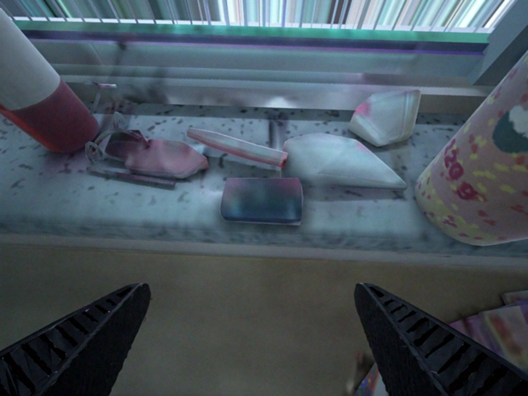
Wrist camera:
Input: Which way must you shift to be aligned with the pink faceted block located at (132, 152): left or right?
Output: Left
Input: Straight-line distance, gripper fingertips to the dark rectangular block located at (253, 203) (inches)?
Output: 2.5 in
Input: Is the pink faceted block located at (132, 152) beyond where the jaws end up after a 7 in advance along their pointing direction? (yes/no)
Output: No
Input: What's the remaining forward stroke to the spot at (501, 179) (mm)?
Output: 27 mm
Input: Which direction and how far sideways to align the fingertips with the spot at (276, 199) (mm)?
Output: 13 mm right
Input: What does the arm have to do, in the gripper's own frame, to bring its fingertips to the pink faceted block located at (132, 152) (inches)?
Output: 4.0 in left, 0.9 in up, 4.0 in forward
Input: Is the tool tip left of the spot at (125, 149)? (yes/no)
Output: No
